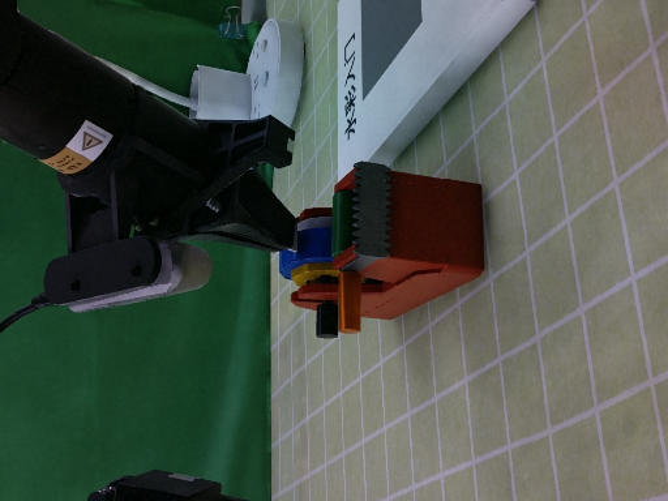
From the lens, the cutter at pixel (373, 201) is about 21 inches away.
From the lens, the housing at pixel (425, 258) is about 21 inches away.
From the lens, pixel (112, 163) is about 18 inches away.
From the lens, the blue binder clip at pixel (235, 30) is about 42 inches away.
